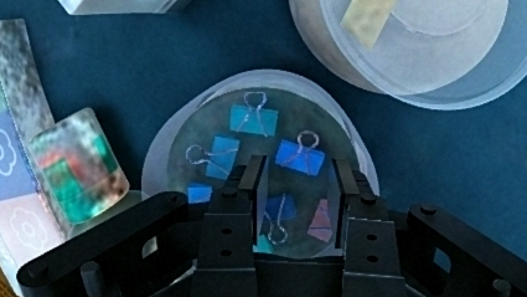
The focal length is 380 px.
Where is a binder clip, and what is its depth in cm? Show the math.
Position in the image: (288, 154)
Opposite edges: (280, 143), (324, 157)
Apparent size = sqrt((324 - 280)^2 + (157 - 143)^2) = 46 px
Real size ≈ 1.9 cm
Depth = focal length * real size / apparent size = 380 * 1.9 / 46 = 15.7 cm
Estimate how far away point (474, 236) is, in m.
0.097
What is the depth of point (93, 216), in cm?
17.7
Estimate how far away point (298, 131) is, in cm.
16.2
